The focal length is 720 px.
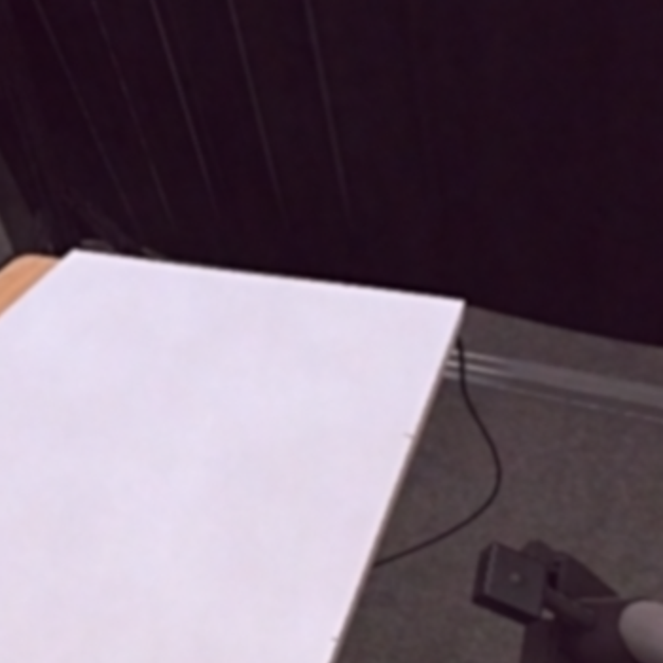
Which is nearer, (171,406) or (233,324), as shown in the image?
(171,406)

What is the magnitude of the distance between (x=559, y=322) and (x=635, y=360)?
17.8cm

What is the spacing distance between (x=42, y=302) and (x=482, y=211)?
3.527 feet

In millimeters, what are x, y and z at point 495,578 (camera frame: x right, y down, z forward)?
(107, 164, 490)

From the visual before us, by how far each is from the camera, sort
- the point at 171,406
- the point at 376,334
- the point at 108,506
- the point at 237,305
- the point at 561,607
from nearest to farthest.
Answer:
the point at 561,607 → the point at 108,506 → the point at 171,406 → the point at 376,334 → the point at 237,305

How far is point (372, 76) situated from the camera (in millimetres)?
1541

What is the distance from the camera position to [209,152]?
1.81 metres

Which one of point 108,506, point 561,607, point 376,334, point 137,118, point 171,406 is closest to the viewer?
point 561,607

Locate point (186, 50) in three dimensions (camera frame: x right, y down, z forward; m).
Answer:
(-0.329, -0.633, 1.621)

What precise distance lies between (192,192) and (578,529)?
1.25m

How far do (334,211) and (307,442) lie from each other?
50.53 inches

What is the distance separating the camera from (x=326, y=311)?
0.77m

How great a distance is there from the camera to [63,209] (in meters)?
1.87

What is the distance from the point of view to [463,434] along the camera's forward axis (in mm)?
1524

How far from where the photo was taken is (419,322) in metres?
0.75

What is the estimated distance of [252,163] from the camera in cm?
182.1

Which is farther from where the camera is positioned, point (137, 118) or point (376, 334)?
point (137, 118)

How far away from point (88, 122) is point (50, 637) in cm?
175.4

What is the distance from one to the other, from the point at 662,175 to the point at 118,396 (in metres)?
1.18

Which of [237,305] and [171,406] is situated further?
[237,305]

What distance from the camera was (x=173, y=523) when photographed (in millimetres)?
557

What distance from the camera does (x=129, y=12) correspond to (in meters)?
1.62

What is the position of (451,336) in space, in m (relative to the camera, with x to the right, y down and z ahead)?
(0.115, 0.005, 0.728)
